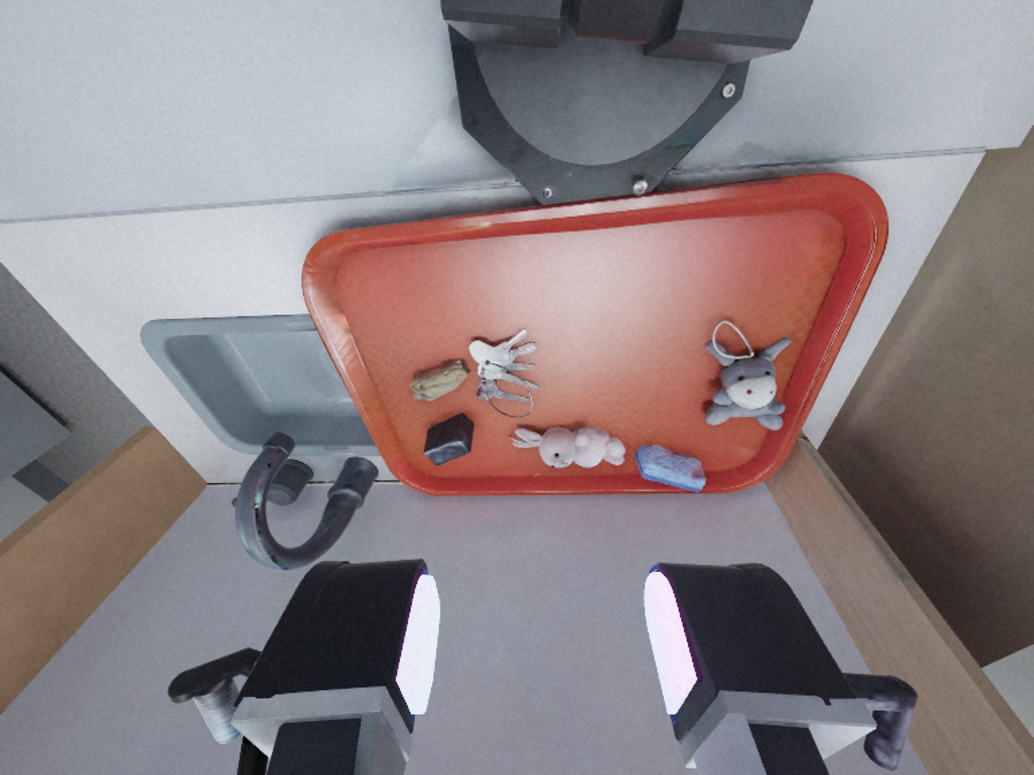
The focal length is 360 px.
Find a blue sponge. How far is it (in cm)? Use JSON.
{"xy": [684, 468], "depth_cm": 36.0}
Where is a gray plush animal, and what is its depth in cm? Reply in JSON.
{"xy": [760, 386], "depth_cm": 27.6}
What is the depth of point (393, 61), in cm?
21.3
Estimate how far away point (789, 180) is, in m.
0.213
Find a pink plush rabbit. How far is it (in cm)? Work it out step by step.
Location: (583, 446)
Edges: (518, 447), (624, 447)
Size in pixels = 624 - 518 = 106 px
Real size: about 10.8 cm
Depth = focal length * real size / size in pixels = 360 * 10.8 / 106 = 36.7 cm
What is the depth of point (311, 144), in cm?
24.2
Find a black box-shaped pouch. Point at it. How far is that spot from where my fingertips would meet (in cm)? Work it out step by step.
Where the fingertips would meet: at (542, 568), depth: about 10.3 cm
Black box-shaped pouch: at (459, 440), depth: about 33.7 cm
Ahead = object depth - fingertip depth = 33.7 - 10.3 = 23.4 cm
Right of the fingertips: about -6.0 cm
Down from the fingertips: about -0.2 cm
Straight-line distance = sqrt(ahead^2 + right^2 + down^2) = sqrt(23.4^2 + (-6.0)^2 + (-0.2)^2) = 24.2 cm
